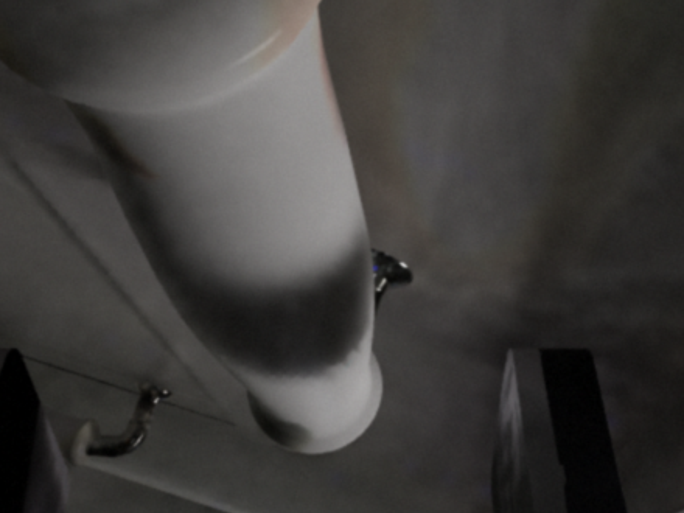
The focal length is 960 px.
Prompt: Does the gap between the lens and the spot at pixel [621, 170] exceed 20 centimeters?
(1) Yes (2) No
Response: 2

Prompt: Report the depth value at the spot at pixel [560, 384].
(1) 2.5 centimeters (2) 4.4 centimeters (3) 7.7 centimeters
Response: 3

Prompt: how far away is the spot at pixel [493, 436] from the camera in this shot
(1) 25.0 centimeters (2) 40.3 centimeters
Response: 1

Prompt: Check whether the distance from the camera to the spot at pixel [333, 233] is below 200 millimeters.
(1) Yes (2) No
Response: 1

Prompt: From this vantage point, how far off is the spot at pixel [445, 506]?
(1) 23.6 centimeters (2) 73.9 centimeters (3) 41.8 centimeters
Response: 3

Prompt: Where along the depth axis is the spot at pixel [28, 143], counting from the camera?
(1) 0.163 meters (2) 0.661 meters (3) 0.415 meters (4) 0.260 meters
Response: 1

